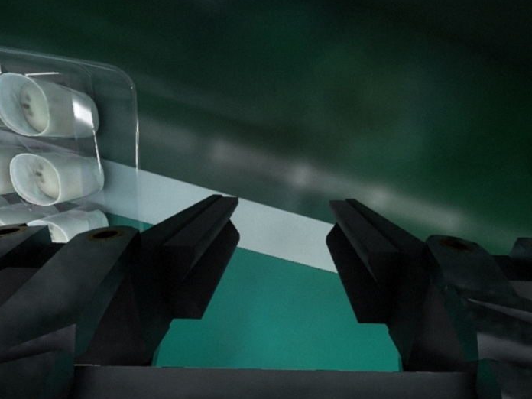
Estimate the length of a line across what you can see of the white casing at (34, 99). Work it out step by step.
Actual size ≈ 3.0 cm
Endpoints: (33, 136), (35, 78)
Size in the image = √((35 − 33)² + (136 − 78)²) = 58 px
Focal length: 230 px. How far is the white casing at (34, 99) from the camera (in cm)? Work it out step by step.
Distance from the camera = focal length × actual size ÷ size in the image = 230 × 3.0 ÷ 58 = 11.9 cm
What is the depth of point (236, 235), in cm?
10.6
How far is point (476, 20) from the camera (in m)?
0.142
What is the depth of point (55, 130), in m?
0.127
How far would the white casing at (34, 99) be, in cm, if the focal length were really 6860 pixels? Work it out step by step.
Distance from the camera = focal length × actual size ÷ size in the image = 6860 × 3.0 ÷ 58 = 354.8 cm
